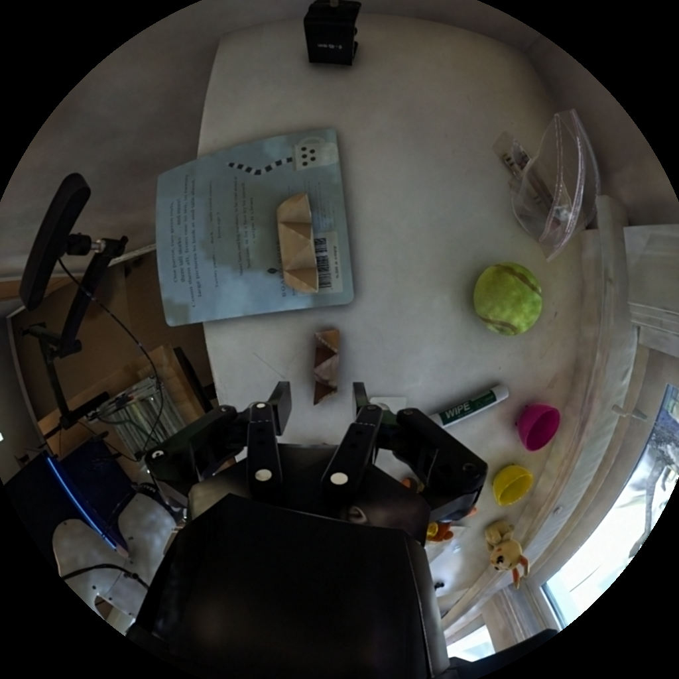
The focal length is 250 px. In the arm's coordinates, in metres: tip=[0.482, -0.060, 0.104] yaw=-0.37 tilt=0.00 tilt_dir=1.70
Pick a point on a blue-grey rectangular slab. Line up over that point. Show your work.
Blue-grey rectangular slab: at (246, 191)
Spot straight below the gripper: (324, 376)
Offset right in the image: about -0.067 m
Offset up in the image: about 0.157 m
Image right, in the arm's axes = (cos(yaw), sin(yaw)) = (cos(-0.37), sin(-0.37)) = (0.932, -0.362)
Image up, in the arm's axes = (-sin(yaw), cos(yaw)) = (0.362, 0.932)
Move = offset right * image right + offset up * image up = -0.067 * (0.932, -0.362) + 0.157 * (0.362, 0.932) = (-0.006, 0.171) m
Goal = tip + move = (0.482, -0.060) + (-0.006, 0.171) = (0.476, 0.111) m
Length of the move = sqrt((-0.006)^2 + 0.171^2) = 0.171 m
Lined up already (within 0.02 m)? 0.171 >= 0.02, so no
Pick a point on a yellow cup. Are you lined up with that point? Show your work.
Yellow cup: at (510, 479)
Spot straight below the gripper: (324, 376)
Offset right in the image: about 0.227 m
Offset up in the image: about -0.146 m
Image right, in the arm's axes = (cos(yaw), sin(yaw)) = (cos(-0.37), sin(-0.37)) = (0.932, -0.362)
Image up, in the arm's axes = (-sin(yaw), cos(yaw)) = (0.362, 0.932)
Move = offset right * image right + offset up * image up = 0.227 * (0.932, -0.362) + (-0.146) * (0.362, 0.932) = (0.159, -0.218) m
Goal = tip + move = (0.482, -0.060) + (0.159, -0.218) = (0.641, -0.278) m
Length of the move = sqrt(0.159^2 + (-0.218)^2) = 0.270 m
Lined up (within 0.02 m)? 0.270 >= 0.02, so no
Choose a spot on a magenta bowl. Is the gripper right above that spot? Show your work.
Magenta bowl: at (541, 420)
Spot straight below the gripper: (324, 376)
Offset right in the image: about 0.269 m
Offset up in the image: about -0.077 m
Image right, in the arm's axes = (cos(yaw), sin(yaw)) = (cos(-0.37), sin(-0.37)) = (0.932, -0.362)
Image up, in the arm's axes = (-sin(yaw), cos(yaw)) = (0.362, 0.932)
Move = offset right * image right + offset up * image up = 0.269 * (0.932, -0.362) + (-0.077) * (0.362, 0.932) = (0.223, -0.169) m
Goal = tip + move = (0.482, -0.060) + (0.223, -0.169) = (0.705, -0.229) m
Length of the move = sqrt(0.223^2 + (-0.169)^2) = 0.280 m
Lined up (within 0.02 m)? 0.280 >= 0.02, so no
